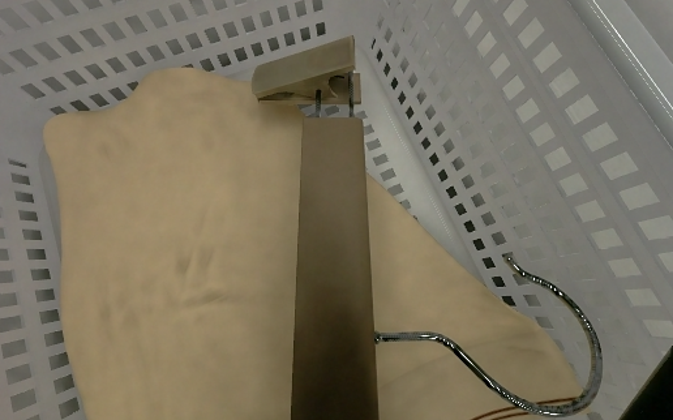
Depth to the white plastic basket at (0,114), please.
about 0.159 m
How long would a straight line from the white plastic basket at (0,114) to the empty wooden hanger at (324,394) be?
about 0.205 m
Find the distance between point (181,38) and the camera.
about 0.163 m
